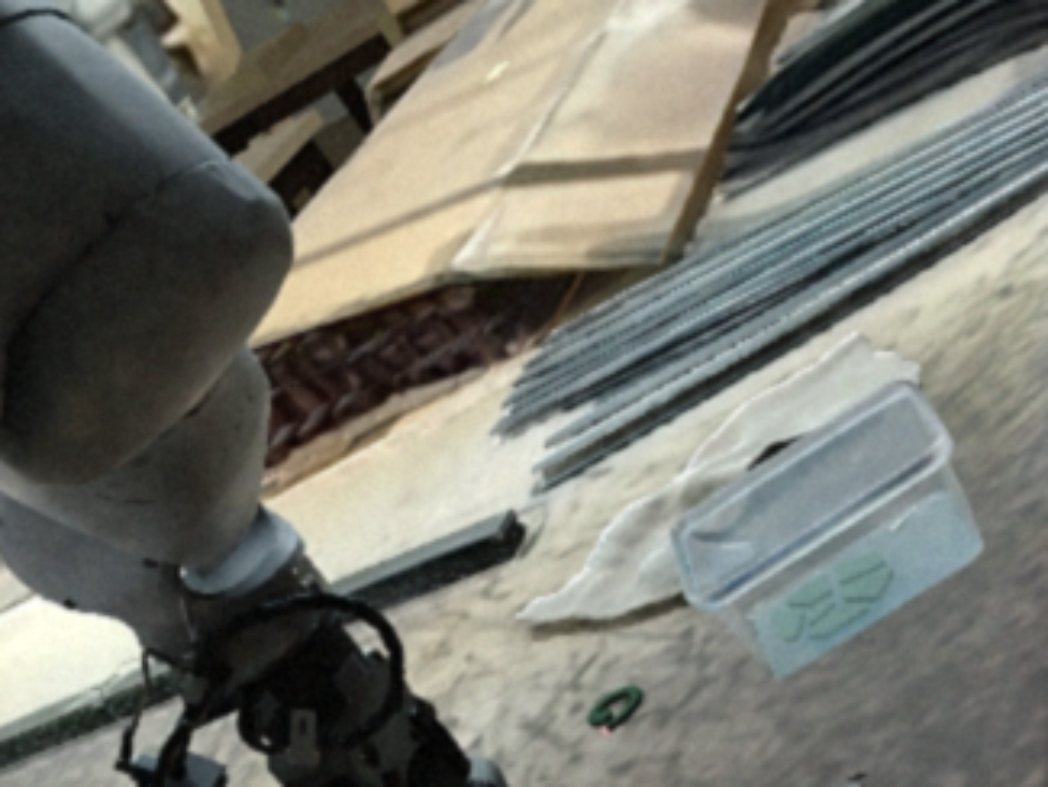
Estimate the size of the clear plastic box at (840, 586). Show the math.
Physical size ≈ 14.7 cm
Opposite edges: (746, 647), (970, 504)
Size in the image = sqrt((970 - 746)^2 + (647 - 504)^2) = 266 px
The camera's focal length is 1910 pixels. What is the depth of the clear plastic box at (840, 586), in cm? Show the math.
Distance from the camera = focal length * physical size / size in the image = 1910 * 14.7 / 266 = 105.6 cm
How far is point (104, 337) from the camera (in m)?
0.462
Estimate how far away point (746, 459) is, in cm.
131.1
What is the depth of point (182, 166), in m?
0.483
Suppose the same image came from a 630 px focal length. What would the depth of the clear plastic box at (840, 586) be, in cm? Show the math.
Distance from the camera = focal length * physical size / size in the image = 630 * 14.7 / 266 = 34.8 cm
